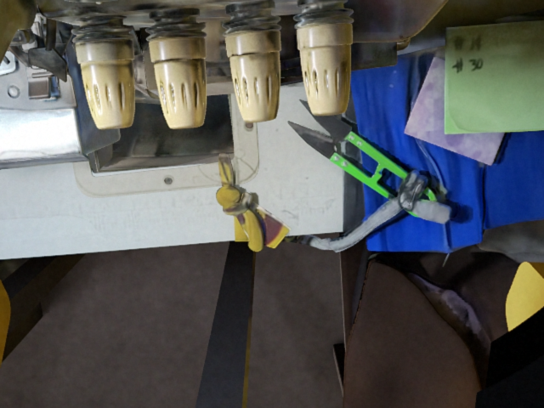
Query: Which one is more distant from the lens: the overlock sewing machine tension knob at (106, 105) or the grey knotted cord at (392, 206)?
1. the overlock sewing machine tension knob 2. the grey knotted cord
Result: 2.
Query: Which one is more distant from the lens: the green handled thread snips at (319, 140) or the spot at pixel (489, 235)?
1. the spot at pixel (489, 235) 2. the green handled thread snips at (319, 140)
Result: 1.
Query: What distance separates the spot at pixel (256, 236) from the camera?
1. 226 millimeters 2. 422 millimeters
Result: 2.
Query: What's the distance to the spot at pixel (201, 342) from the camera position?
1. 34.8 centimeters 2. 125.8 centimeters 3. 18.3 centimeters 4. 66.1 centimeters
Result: 2.
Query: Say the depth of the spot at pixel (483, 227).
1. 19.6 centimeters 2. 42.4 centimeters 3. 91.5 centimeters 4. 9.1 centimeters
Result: 2.
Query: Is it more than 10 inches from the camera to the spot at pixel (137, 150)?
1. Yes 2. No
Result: 1.
